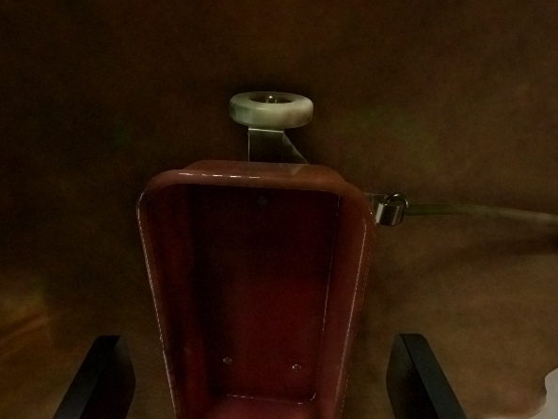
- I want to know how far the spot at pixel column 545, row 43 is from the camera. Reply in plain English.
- The range from the camera to the spot at pixel column 545, row 43 is 0.078 metres.
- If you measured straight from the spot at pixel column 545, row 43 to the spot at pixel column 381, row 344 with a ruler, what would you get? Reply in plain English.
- A straight line from the spot at pixel column 545, row 43 to the spot at pixel column 381, row 344 would be 0.105 metres long.
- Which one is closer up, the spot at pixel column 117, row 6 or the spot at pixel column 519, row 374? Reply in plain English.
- Comparing how far the spot at pixel column 117, row 6 and the spot at pixel column 519, row 374 are from the camera, the nearer is the spot at pixel column 117, row 6.
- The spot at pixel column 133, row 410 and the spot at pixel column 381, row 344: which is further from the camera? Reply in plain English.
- Of the spot at pixel column 133, row 410 and the spot at pixel column 381, row 344, the one sitting further away is the spot at pixel column 133, row 410.
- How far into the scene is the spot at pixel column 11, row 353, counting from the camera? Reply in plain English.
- From the look of it, the spot at pixel column 11, row 353 is 0.124 metres from the camera.
